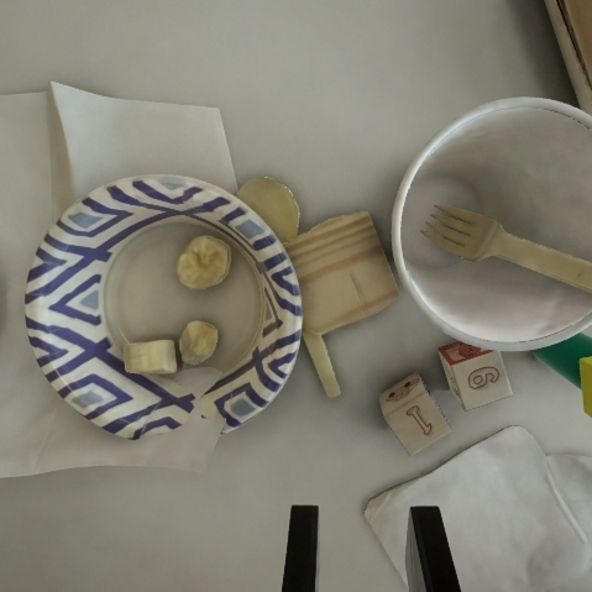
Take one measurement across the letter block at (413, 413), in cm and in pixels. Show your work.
Physical size: about 3.1 cm
Edges: (390, 428), (435, 400)
Size in the image = sqrt((435 - 390)^2 + (428 - 400)^2) = 53 px
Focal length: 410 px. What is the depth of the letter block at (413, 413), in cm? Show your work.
Depth = focal length * physical size / size in the image = 410 * 3.1 / 53 = 24.0 cm
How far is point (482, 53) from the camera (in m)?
0.244
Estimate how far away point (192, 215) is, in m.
0.233
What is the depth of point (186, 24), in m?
0.239
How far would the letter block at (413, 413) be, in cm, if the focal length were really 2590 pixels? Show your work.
Depth = focal length * physical size / size in the image = 2590 * 3.1 / 53 = 151.5 cm
